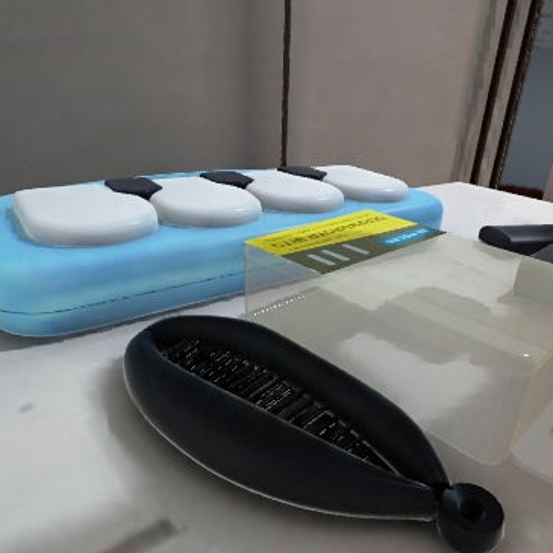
Give me the range from the camera to the clear plastic case @ x=368, y=284. [millimeters] About 149 mm
Is it more than 90 mm from the camera to the point at x=115, y=229? True or false? True
Depth check: which is nearer the camera, the point at x=246, y=220 or the blue toy piano @ x=14, y=241? The blue toy piano @ x=14, y=241
Give the range difference of the point at x=459, y=224 relative to the point at x=114, y=211. [millimeters] About 144 mm
Is the distance from the camera to the point at x=215, y=461 greater than the distance to the point at x=493, y=21? True or false? False
What is the distance between the clear plastic case @ x=368, y=284 and the blue toy piano @ x=14, y=241, measured point to point, in millimeters? About 145 mm
How far does the camera sit from the point at x=178, y=431, in millimeters? About 124 mm
